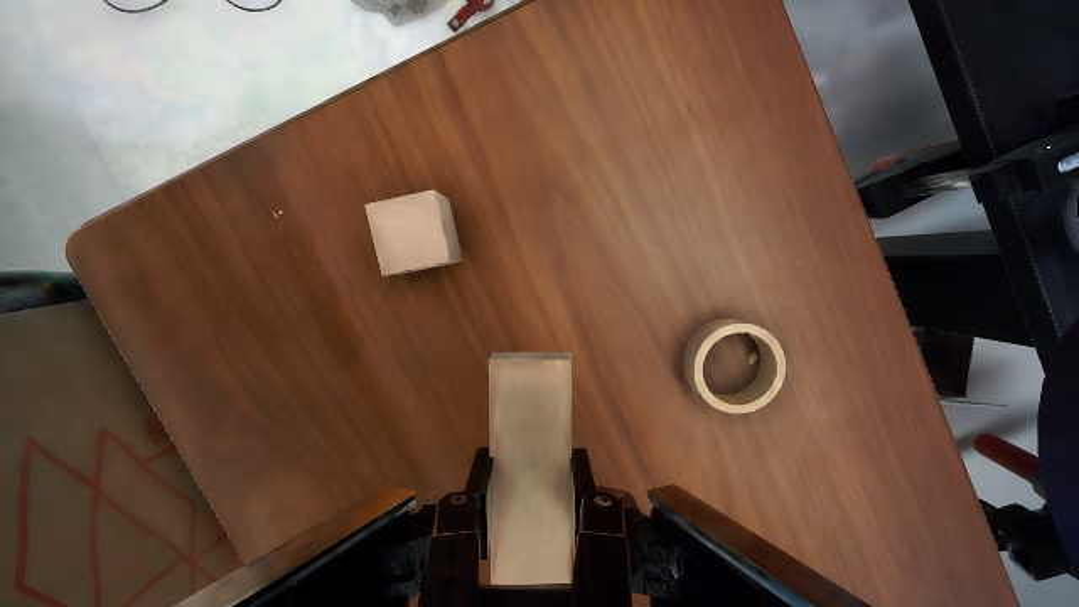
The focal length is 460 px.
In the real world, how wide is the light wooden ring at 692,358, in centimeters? Roughly 4.3 cm.
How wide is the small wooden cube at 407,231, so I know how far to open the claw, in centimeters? Maybe 3.3 cm.
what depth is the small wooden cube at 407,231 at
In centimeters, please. 18.1 cm.
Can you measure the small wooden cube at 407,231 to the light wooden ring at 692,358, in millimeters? Approximately 133 mm.
